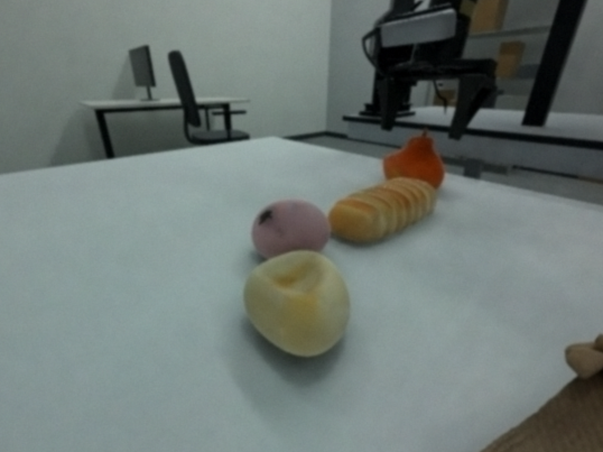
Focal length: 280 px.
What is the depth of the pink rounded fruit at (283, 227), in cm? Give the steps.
Physical size ≈ 6.8 cm
Edge pixels: (251, 231), (329, 222)
Apparent size = sqrt((329 - 251)^2 + (231 - 222)^2) = 79 px
Depth = focal length * physical size / apparent size = 280 * 6.8 / 79 = 24.1 cm
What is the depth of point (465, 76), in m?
0.33
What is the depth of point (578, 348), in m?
0.12
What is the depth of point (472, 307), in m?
0.20
